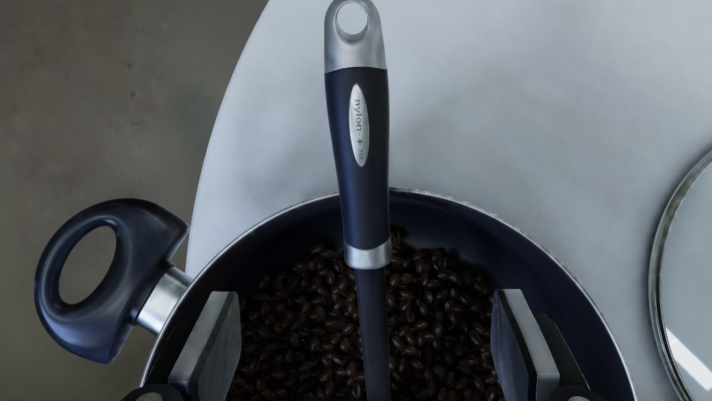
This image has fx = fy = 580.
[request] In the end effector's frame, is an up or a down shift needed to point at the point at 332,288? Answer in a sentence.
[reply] Shift down.
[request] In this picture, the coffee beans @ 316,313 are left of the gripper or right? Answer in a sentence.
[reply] It's left for the coffee beans @ 316,313.
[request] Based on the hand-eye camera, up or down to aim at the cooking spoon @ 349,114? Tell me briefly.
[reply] Up, in the camera frame.
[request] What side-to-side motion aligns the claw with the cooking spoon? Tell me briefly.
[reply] Roughly 0.008m to the left for the cooking spoon.
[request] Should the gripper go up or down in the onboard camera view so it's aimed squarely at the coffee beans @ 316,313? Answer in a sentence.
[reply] It's down.
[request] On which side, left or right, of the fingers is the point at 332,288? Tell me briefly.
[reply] Looks like left.
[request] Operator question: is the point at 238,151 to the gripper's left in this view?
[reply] yes
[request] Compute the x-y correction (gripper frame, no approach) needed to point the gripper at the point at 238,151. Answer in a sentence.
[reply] Move 0.091m to the left and 0.036m down.
